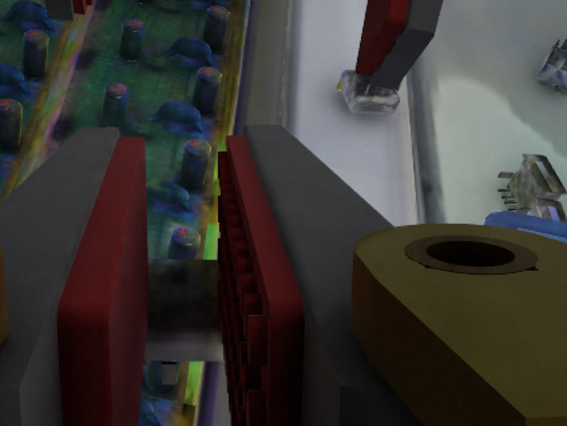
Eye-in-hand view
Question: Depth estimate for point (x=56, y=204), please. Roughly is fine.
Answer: roughly 7 centimeters

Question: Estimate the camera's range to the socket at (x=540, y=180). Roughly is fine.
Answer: roughly 24 centimeters

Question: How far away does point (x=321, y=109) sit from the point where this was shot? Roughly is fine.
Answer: roughly 25 centimeters

